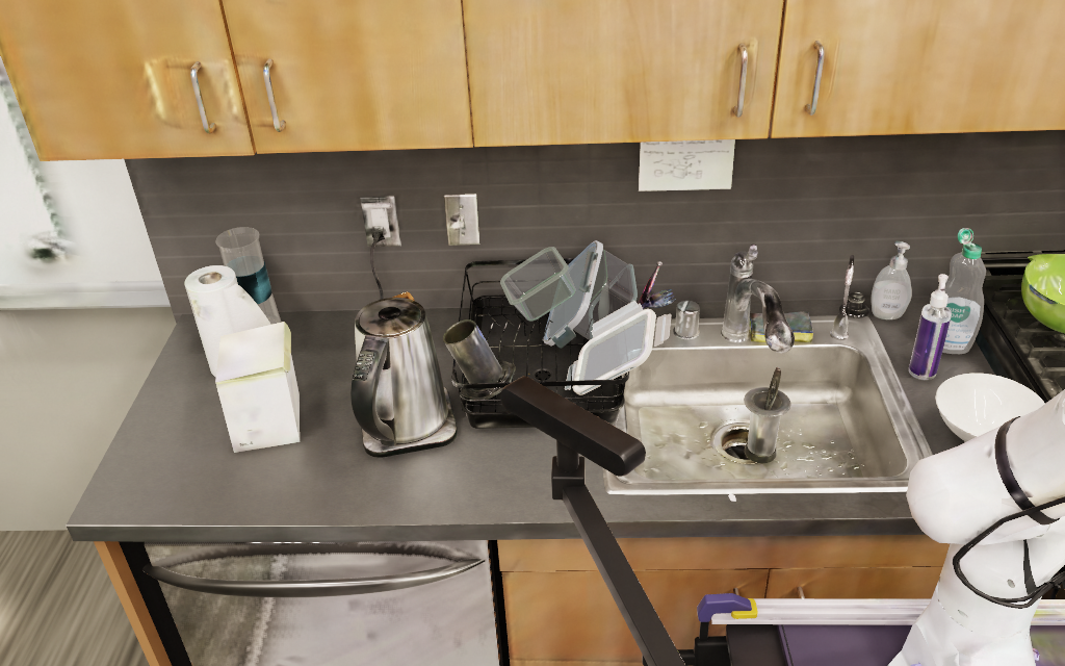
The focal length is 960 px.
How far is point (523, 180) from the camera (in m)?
1.858
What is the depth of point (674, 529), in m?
1.539
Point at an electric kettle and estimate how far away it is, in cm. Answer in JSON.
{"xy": [391, 360], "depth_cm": 158.0}
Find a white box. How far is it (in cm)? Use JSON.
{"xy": [245, 392], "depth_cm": 163.2}
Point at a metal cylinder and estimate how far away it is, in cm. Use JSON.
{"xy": [462, 350], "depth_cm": 163.5}
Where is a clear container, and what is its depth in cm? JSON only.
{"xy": [535, 284], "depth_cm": 194.0}
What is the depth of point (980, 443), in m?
1.033
